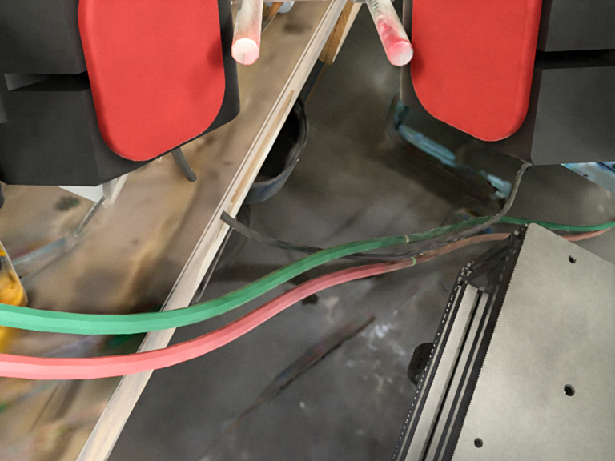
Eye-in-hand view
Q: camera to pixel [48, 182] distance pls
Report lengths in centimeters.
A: 12 cm.
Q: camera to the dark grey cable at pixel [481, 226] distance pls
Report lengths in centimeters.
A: 88 cm.
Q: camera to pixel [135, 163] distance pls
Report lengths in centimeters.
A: 13 cm.
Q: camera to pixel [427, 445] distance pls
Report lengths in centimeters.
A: 84 cm.
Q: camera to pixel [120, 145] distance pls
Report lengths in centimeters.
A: 12 cm.
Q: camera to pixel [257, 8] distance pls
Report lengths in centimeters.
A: 14 cm.
